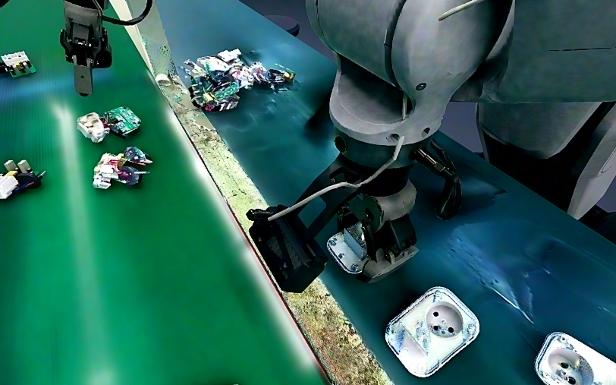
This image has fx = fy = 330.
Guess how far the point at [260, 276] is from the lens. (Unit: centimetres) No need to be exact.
38 centimetres
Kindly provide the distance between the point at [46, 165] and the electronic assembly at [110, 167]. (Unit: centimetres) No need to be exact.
15 centimetres
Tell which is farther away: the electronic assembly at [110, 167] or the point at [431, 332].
The electronic assembly at [110, 167]
